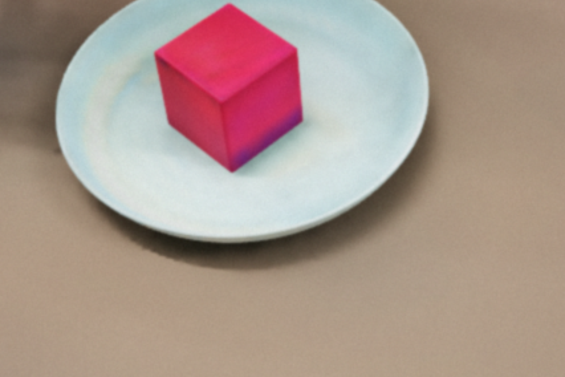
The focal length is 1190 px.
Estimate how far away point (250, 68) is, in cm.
55.3
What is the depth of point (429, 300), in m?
0.526
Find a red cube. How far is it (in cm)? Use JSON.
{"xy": [200, 69], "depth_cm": 55.4}
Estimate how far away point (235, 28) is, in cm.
57.1
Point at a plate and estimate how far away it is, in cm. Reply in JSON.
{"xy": [353, 35], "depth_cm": 63.2}
